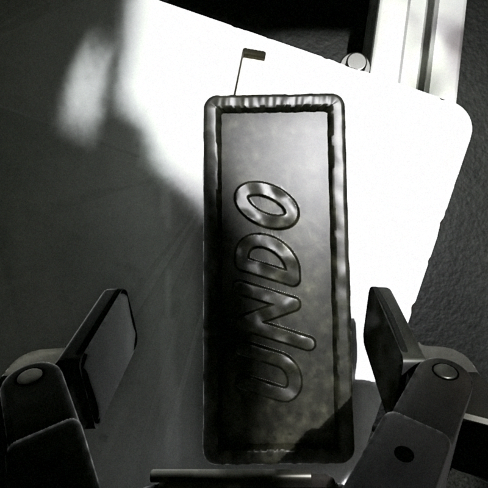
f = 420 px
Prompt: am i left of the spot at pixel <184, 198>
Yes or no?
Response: no

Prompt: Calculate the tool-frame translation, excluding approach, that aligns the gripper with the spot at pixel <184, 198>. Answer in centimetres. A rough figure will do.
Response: Move the gripper 3 cm left and 2 cm up.

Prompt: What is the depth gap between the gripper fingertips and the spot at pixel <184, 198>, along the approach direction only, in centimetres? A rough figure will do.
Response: About 4 cm, forward only.

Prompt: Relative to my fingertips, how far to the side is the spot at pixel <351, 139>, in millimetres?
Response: Probably 39 mm right.

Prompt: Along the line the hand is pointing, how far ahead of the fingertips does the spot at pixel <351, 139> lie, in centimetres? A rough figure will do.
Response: About 5 cm.

